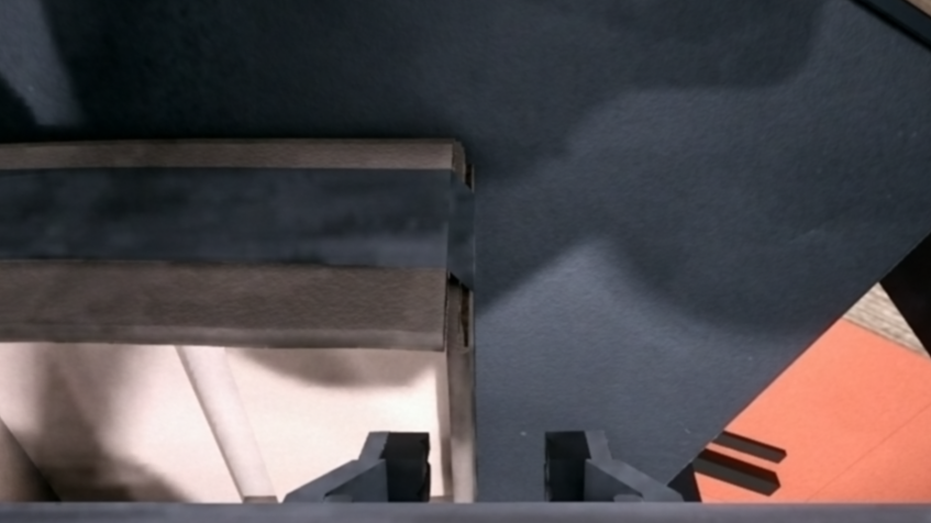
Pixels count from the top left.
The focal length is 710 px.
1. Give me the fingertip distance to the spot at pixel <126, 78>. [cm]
~16.9 cm
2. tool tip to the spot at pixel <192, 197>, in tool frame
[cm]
8.6 cm left, 5.8 cm up, 4.6 cm forward
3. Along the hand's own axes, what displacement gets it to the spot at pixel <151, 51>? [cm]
10.7 cm left, 10.0 cm up, 7.7 cm forward
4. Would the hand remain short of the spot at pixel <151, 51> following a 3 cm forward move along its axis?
yes
